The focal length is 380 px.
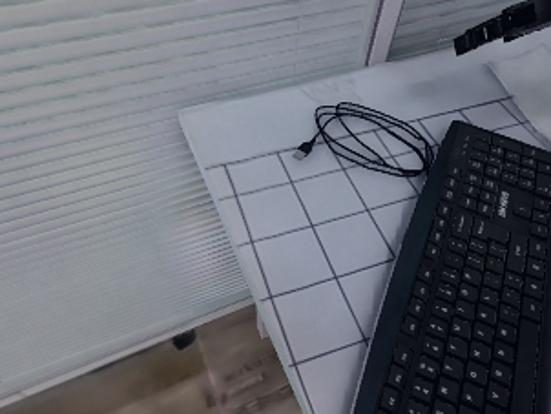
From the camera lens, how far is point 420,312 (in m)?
0.342

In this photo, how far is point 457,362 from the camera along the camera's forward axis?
0.316 meters

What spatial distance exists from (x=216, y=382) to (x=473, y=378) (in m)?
0.853

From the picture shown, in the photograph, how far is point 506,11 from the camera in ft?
1.171

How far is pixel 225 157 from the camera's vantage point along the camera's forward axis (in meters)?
0.488

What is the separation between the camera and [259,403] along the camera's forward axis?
98.9cm

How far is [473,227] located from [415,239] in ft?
0.225

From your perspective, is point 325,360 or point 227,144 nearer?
point 325,360

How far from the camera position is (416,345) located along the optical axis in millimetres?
324

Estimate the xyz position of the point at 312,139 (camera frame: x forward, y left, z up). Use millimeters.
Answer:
(503, -49, 86)

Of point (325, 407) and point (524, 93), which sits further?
point (524, 93)

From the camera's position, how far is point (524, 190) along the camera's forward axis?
1.459 feet

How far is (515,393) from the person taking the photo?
0.304 metres

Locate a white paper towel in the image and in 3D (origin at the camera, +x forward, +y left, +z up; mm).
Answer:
(548, 99), at (566, -395, 154)

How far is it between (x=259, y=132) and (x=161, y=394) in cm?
82.0

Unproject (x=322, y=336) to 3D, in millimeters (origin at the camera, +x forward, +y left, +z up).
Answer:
(349, -43, -121)

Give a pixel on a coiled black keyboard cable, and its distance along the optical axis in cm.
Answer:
(307, 146), 49.2 cm

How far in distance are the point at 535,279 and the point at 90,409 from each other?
3.463 feet
